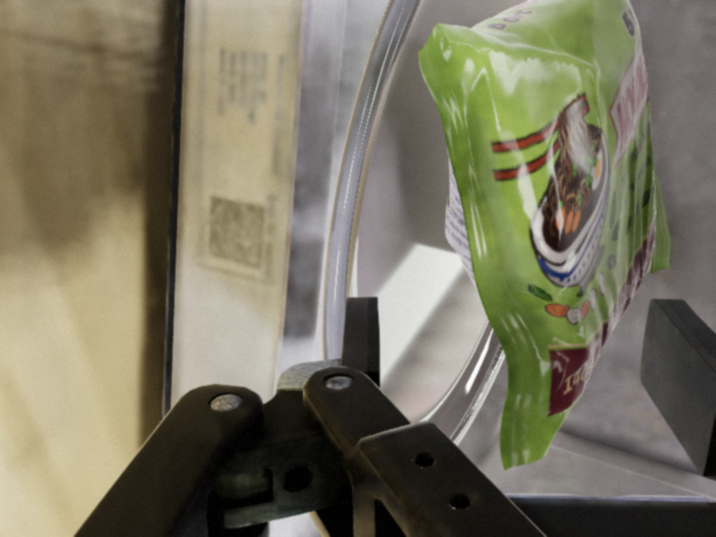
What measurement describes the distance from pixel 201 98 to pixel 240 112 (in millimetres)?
12

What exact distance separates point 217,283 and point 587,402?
0.922ft

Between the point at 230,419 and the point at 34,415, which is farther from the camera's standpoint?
the point at 34,415

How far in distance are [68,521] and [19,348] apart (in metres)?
0.056

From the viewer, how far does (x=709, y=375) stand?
13.1cm

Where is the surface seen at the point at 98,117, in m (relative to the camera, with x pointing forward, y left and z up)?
(0.173, 0.063, 0.036)

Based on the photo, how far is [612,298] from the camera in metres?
0.268

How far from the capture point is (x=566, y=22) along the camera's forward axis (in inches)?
9.50

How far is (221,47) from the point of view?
0.527 feet

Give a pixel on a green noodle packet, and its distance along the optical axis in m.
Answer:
(534, 204), 0.207 m

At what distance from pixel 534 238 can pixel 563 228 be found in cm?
1.1

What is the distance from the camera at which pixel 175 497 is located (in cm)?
9.4

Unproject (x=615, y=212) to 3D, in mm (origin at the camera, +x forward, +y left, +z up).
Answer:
(259, -94, 20)

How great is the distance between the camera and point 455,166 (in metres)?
0.206

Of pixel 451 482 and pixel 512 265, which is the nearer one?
pixel 451 482

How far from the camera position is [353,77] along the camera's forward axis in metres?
0.196

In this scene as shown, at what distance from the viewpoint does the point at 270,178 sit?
6.33 inches

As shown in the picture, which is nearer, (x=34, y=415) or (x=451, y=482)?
(x=451, y=482)
